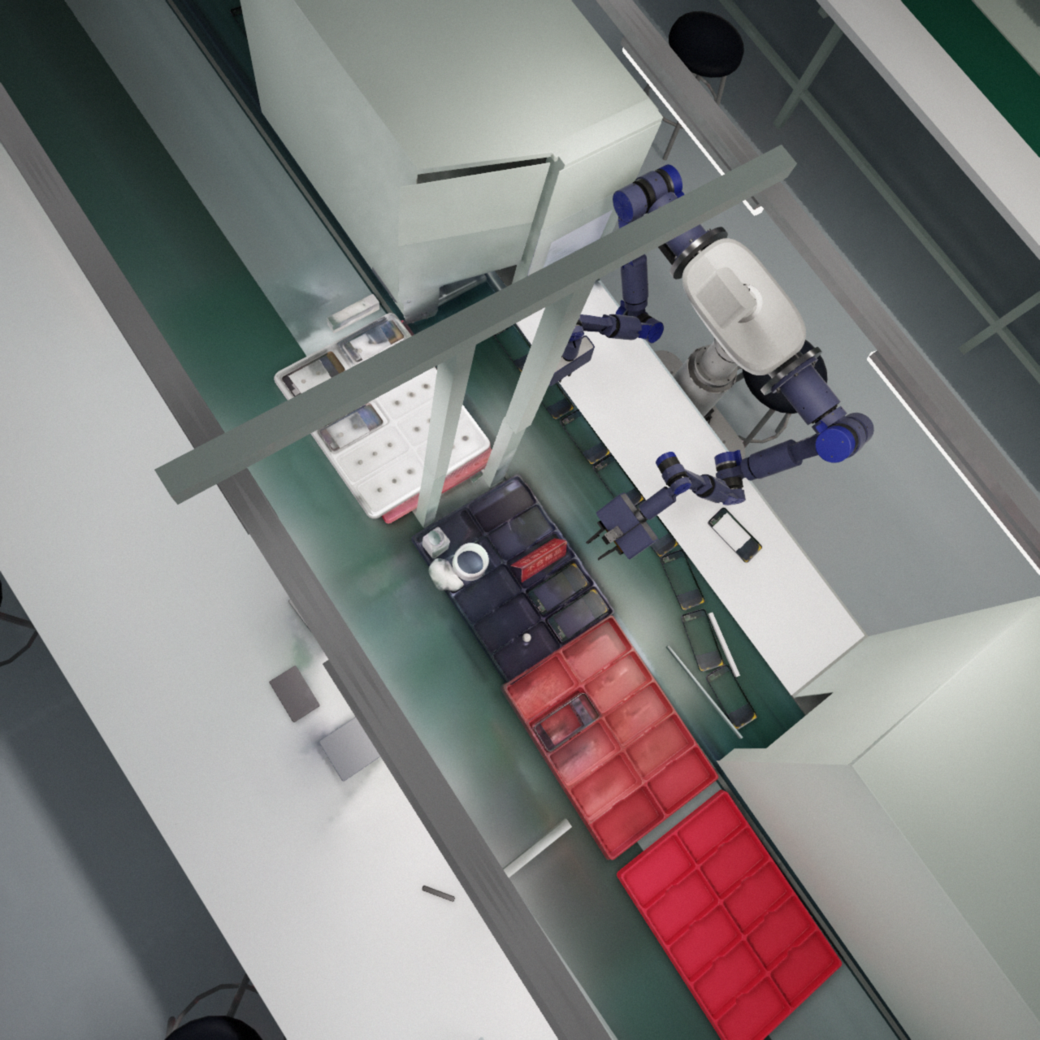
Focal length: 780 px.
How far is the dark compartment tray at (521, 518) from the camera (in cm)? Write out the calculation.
True span ≈ 47.8 cm
Edge pixels: (466, 503), (560, 647)
Span in the image = sqrt((560 - 466)^2 + (647 - 503)^2) = 172 px
Depth = focal length * true span / span in the image = 780 * 47.8 / 172 = 216.8 cm
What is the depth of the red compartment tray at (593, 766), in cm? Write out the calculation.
True span ≈ 52.0 cm
Edge pixels: (554, 650), (664, 820)
Span in the image = sqrt((664 - 554)^2 + (820 - 650)^2) = 202 px
Depth = focal length * true span / span in the image = 780 * 52.0 / 202 = 200.8 cm
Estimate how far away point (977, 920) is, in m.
1.450
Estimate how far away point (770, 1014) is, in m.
1.949
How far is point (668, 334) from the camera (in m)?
3.370
